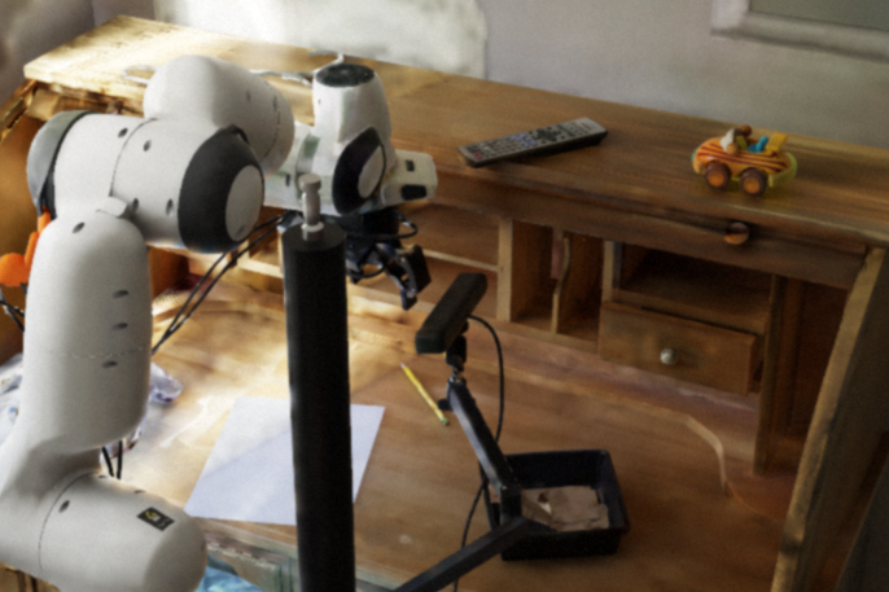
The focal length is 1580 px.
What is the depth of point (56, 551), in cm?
139.4
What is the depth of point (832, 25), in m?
1.975
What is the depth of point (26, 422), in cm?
137.8
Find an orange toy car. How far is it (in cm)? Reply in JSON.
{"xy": [748, 167], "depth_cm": 186.5}
